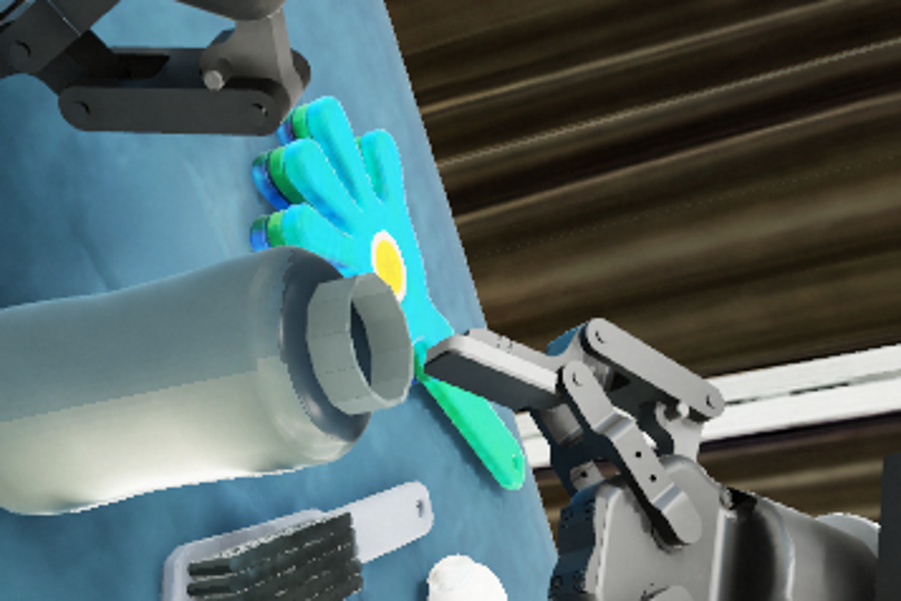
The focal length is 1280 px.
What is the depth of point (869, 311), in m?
1.05
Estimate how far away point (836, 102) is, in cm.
91.4
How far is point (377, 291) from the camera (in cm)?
34.0
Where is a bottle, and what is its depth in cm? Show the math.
Position in the image: (107, 385)
Edge pixels: (155, 280), (201, 482)
Apparent size = √((201 − 155)² + (482 − 280)²) = 207 px
True size ≈ 5.5 cm
Distance = focal length × true size ÷ apparent size = 1280 × 5.5 ÷ 207 = 34.0 cm
